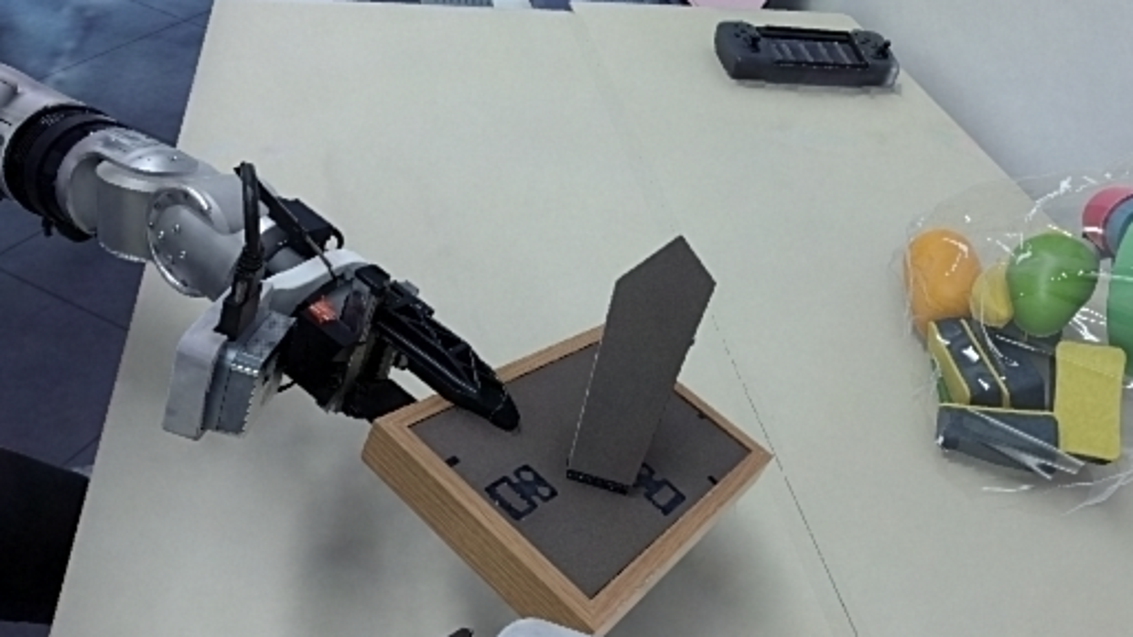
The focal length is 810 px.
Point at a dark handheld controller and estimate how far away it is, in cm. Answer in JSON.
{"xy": [851, 51], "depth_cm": 98.8}
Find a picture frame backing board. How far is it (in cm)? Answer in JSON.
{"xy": [633, 435], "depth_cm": 35.7}
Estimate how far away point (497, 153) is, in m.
0.754
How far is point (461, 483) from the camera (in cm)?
31.8
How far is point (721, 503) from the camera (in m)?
0.376
